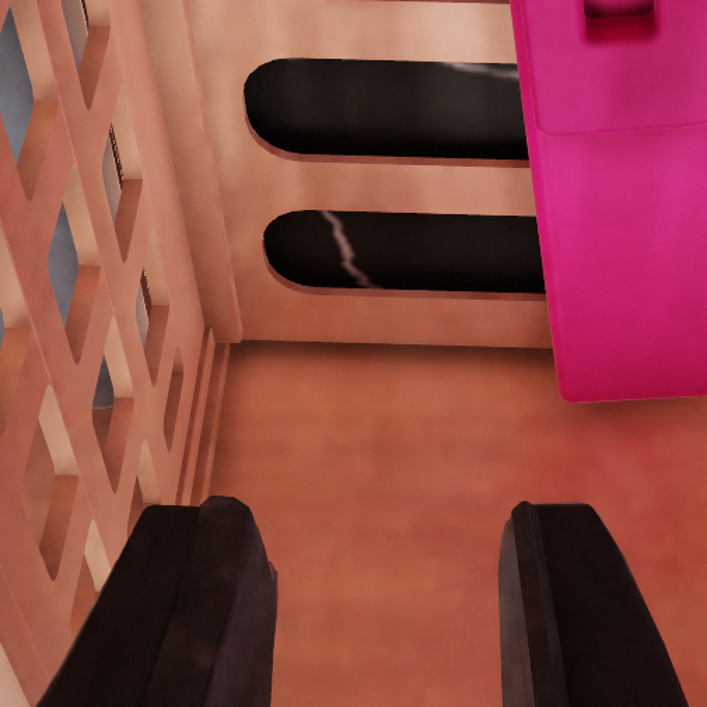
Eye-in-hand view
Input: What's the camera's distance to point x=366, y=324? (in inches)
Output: 8.2 inches.
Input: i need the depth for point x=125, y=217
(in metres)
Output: 0.166 metres.
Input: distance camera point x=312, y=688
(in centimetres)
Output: 17.9 centimetres.
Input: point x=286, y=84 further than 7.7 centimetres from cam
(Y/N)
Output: Y.
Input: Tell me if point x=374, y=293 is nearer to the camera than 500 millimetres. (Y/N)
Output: Y.
